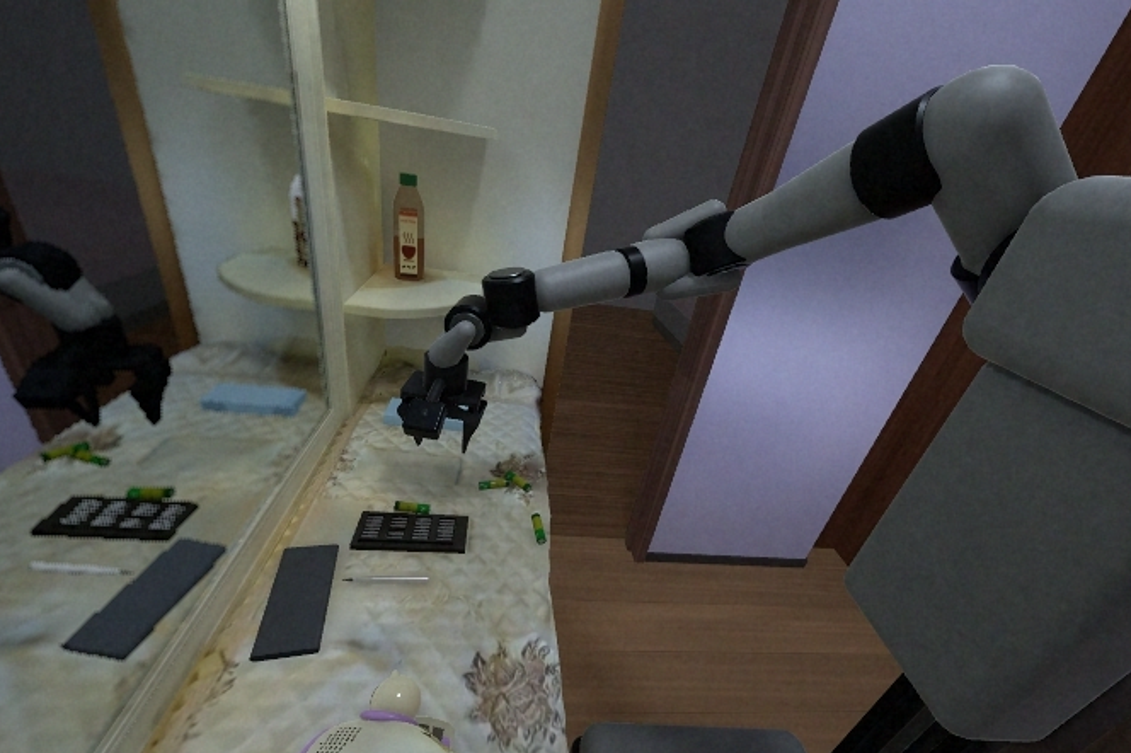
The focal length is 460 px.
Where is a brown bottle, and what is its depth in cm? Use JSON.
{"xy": [411, 259], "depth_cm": 88.2}
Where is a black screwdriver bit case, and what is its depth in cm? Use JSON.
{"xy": [411, 546], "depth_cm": 60.4}
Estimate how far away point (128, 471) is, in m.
0.352
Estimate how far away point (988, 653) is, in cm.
34.9
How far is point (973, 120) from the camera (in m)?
0.338
